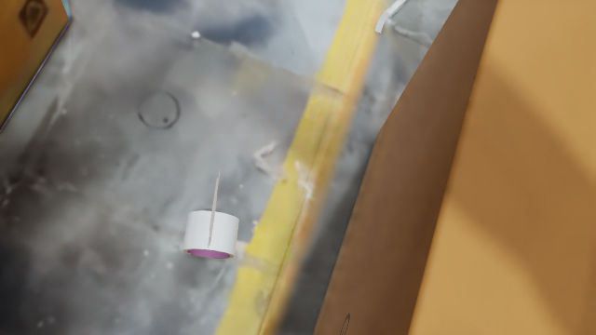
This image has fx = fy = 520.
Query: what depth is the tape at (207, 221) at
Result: 984 millimetres
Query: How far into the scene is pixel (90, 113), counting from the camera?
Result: 1115 millimetres
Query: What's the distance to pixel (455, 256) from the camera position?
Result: 381 millimetres
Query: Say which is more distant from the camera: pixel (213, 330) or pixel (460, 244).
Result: pixel (213, 330)
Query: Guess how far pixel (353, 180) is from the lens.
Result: 1173 millimetres
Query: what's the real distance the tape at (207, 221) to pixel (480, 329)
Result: 688 millimetres
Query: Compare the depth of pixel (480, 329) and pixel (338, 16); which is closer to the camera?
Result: pixel (480, 329)
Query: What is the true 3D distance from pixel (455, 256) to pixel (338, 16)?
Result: 1027 millimetres
